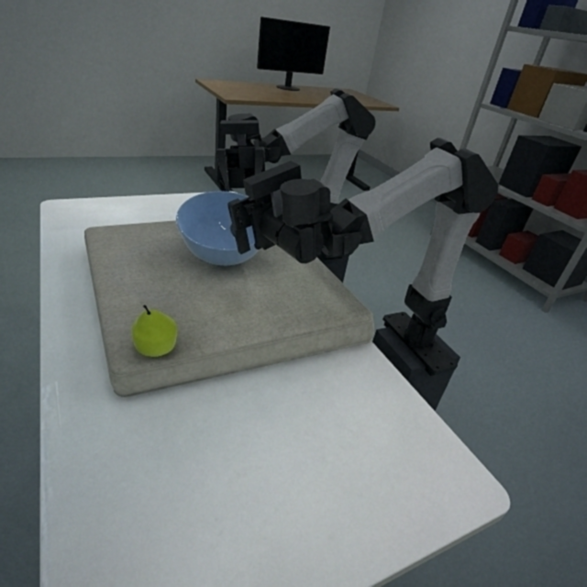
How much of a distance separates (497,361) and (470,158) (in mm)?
1666

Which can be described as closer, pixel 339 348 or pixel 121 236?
pixel 339 348

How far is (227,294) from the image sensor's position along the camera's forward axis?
0.829 meters

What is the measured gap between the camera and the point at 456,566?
1.242m

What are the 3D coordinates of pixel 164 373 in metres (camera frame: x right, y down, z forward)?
(-0.206, 0.128, 0.670)

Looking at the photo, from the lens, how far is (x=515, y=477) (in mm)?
1523

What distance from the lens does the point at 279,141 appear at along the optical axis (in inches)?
42.41

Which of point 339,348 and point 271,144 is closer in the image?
point 339,348

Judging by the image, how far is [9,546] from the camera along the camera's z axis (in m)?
1.136

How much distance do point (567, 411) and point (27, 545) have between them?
6.729 feet

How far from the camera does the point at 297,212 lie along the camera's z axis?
605 mm

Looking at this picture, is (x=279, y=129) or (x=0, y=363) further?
(x=0, y=363)

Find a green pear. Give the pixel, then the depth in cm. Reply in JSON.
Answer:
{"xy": [149, 332], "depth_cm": 63.1}

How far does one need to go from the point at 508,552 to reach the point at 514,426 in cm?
55.6

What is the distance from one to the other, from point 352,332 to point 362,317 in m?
0.036

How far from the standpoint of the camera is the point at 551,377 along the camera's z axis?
6.597ft

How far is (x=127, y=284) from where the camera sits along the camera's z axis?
81.4 cm

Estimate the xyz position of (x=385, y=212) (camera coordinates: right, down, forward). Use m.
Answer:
(0.148, -0.130, 0.672)
